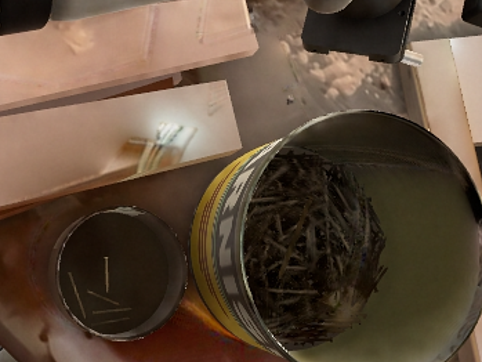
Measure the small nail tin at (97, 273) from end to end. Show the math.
Actual size ≈ 10.5 cm
Opposite edges: (48, 273), (187, 273)
Size in the image = 187 - 48 = 139 px
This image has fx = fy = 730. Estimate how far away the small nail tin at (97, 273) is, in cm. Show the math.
Depth = focal length · actual size / size in the image = 730 · 10.5 / 139 = 55.1 cm
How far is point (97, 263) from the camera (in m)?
0.579
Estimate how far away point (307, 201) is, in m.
0.576
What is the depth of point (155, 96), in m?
0.545
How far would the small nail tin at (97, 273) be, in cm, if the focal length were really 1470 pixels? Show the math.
Depth = focal length · actual size / size in the image = 1470 · 10.5 / 139 = 111.0 cm
